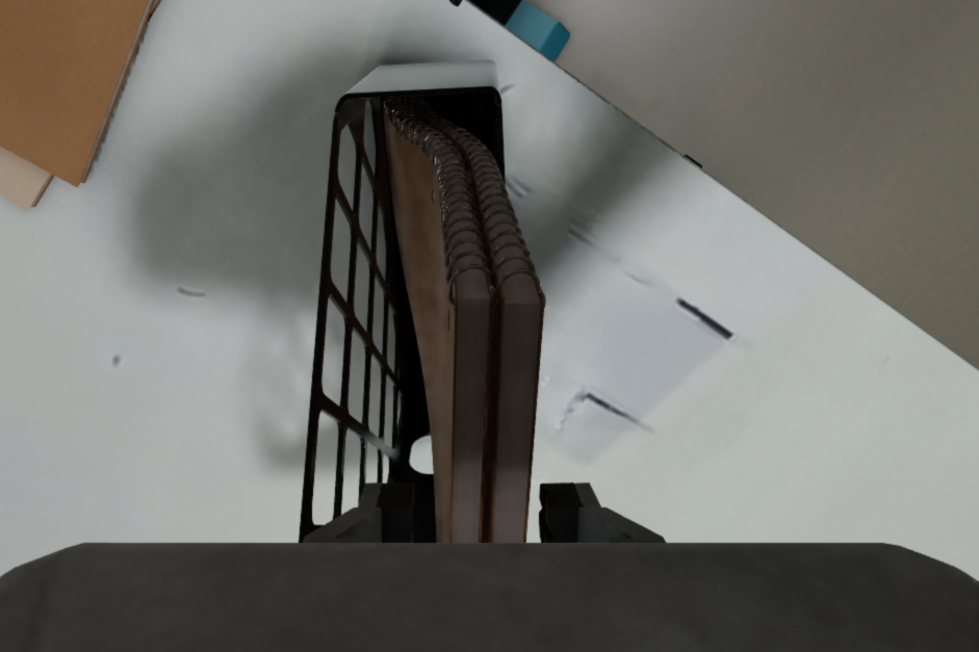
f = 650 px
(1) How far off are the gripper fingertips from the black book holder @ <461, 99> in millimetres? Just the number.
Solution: 253
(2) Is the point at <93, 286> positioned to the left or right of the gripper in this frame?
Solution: left
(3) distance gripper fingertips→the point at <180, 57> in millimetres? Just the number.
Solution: 320
